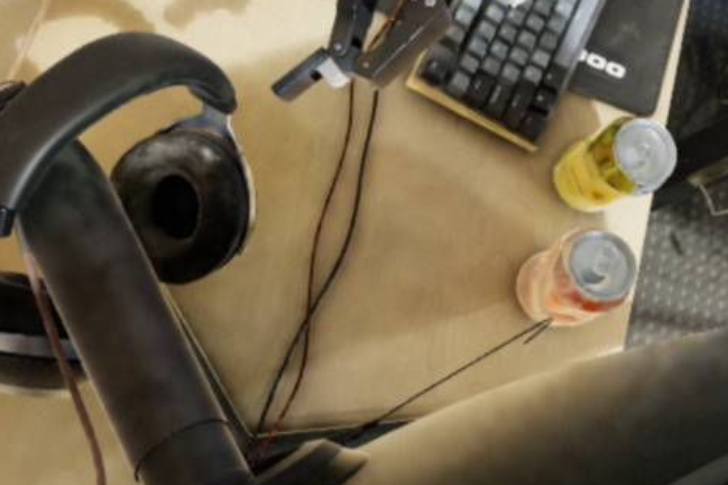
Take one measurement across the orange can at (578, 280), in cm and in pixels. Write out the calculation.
Real size ≈ 6.8 cm
Edge pixels: (553, 243), (601, 314)
Size in pixels = √((601 − 553)² + (314 − 243)²) = 86 px
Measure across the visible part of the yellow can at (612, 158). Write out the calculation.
Real size ≈ 6.5 cm
Edge pixels: (601, 126), (627, 200)
Size in pixels = √((627 − 601)² + (200 − 126)²) = 78 px
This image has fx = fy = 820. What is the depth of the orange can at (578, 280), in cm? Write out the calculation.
Distance = focal length × real size ÷ size in pixels = 820 × 6.8 ÷ 86 = 64.8 cm
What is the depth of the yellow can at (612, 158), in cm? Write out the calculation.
Distance = focal length × real size ÷ size in pixels = 820 × 6.5 ÷ 78 = 68.3 cm
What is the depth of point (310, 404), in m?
0.680
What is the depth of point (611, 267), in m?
0.623
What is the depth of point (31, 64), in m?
0.724
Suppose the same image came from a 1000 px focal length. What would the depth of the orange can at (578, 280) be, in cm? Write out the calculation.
Distance = focal length × real size ÷ size in pixels = 1000 × 6.8 ÷ 86 = 79.1 cm
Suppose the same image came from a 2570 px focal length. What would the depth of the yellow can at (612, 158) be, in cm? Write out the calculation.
Distance = focal length × real size ÷ size in pixels = 2570 × 6.5 ÷ 78 = 214.2 cm
